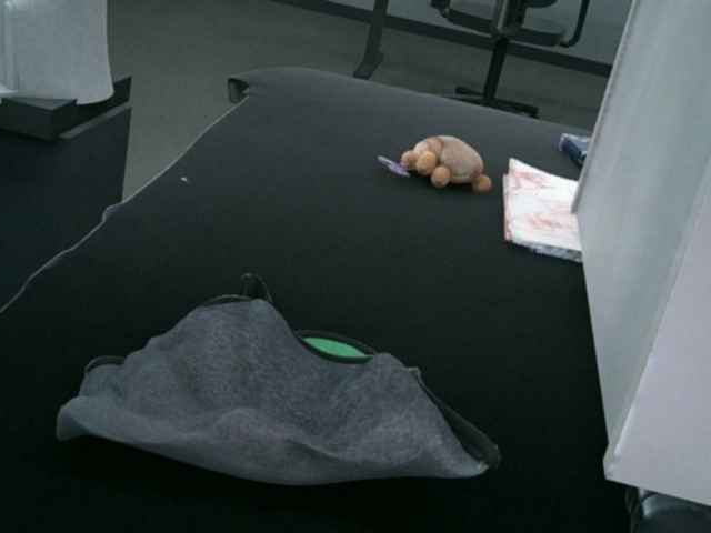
- From the viewpoint of this shot, is pixel column 101, row 70 under 60cm away?
- No.
- Which is closer: the beige plush keychain seen at column 434, row 157, pixel column 280, row 348?
- Pixel column 280, row 348.
- Of the gray towel seen at column 213, row 372 and pixel column 483, row 157, which sits deeper in the scene?
- Pixel column 483, row 157.
- i need the depth for pixel column 402, row 491
In cm, please. No need to be exact.
- 48cm.
- distance the beige plush keychain seen at column 434, row 157 and pixel column 180, row 493
In cm, please. No need to be exact.
- 55cm.
